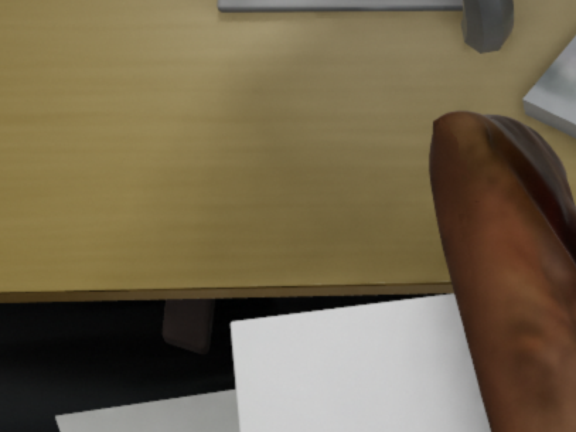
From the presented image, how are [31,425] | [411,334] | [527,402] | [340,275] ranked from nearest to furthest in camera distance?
[527,402]
[411,334]
[340,275]
[31,425]

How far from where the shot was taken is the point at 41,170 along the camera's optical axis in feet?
5.241

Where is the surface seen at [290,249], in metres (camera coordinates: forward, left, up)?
(1.549, -0.002, -0.028)

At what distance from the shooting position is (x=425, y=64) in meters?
1.596

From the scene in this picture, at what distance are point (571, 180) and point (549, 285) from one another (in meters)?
0.477

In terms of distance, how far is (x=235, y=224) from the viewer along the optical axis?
1562 mm

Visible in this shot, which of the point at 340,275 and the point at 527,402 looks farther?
the point at 340,275

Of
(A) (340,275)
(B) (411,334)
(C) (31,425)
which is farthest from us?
(C) (31,425)

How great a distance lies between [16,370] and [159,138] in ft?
2.642

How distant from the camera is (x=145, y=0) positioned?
5.399ft

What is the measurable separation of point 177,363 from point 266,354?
3.631ft

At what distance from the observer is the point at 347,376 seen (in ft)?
3.944

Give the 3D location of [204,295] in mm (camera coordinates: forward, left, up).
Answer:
(1562, 70, -67)

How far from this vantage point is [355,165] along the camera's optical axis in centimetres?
157.0

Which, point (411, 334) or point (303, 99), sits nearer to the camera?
point (411, 334)

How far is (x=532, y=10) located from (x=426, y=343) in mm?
493

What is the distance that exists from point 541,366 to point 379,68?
1.929 feet

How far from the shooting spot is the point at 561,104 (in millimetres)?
1543

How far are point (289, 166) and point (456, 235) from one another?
0.481 metres

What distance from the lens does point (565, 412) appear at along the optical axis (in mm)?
1050

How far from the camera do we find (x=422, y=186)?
5.108 feet

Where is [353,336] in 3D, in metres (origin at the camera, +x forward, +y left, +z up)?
(1.211, -0.043, -0.079)

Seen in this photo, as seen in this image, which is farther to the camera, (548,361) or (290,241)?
(290,241)
